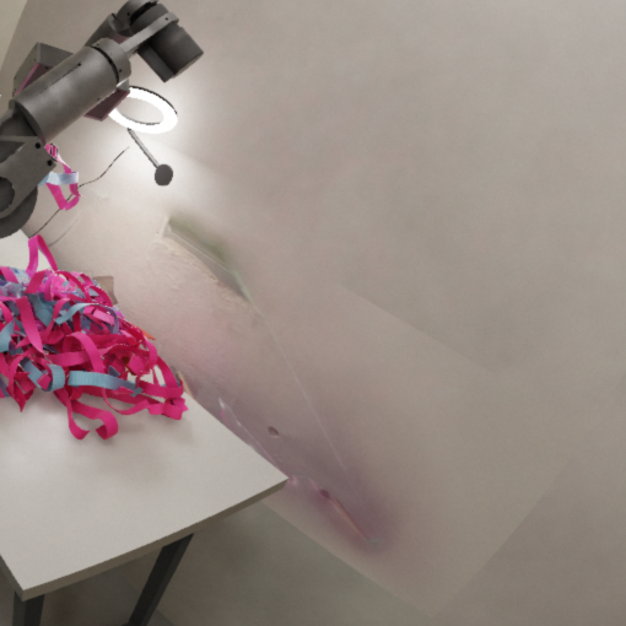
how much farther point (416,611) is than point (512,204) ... 11.7 cm.
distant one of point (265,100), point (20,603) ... Point (265,100).
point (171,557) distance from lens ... 78.1 cm.
